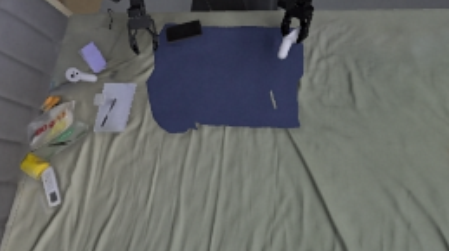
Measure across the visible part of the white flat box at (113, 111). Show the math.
Actual size ≈ 21.5 cm
Opposite edges: (109, 131), (120, 83)
Apparent size = sqrt((120 - 109)^2 + (131 - 83)^2) = 49 px
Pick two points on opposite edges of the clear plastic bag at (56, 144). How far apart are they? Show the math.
Actual size ≈ 24.5 cm
Opposite edges: (39, 157), (86, 123)
Apparent size = sqrt((86 - 39)^2 + (157 - 123)^2) = 58 px
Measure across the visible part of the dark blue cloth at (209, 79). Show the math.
Actual size ≈ 63.9 cm
Opposite edges: (149, 77), (297, 82)
Apparent size = sqrt((297 - 149)^2 + (82 - 77)^2) = 148 px
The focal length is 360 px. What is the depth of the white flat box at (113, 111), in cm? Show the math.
Distance from the camera = focal length * actual size / apparent size = 360 * 21.5 / 49 = 158.0 cm
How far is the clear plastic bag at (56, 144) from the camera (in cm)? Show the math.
Distance from the camera = focal length * actual size / apparent size = 360 * 24.5 / 58 = 152.1 cm
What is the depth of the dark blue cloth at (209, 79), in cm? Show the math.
Distance from the camera = focal length * actual size / apparent size = 360 * 63.9 / 148 = 155.4 cm
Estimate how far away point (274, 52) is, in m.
1.495
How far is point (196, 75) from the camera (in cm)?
153.1
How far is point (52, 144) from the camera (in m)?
1.533
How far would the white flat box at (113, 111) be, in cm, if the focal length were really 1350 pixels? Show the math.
Distance from the camera = focal length * actual size / apparent size = 1350 * 21.5 / 49 = 592.3 cm
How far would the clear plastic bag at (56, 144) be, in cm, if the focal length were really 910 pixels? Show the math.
Distance from the camera = focal length * actual size / apparent size = 910 * 24.5 / 58 = 384.4 cm
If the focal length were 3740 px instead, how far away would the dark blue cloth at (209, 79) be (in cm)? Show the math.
Distance from the camera = focal length * actual size / apparent size = 3740 * 63.9 / 148 = 1614.8 cm
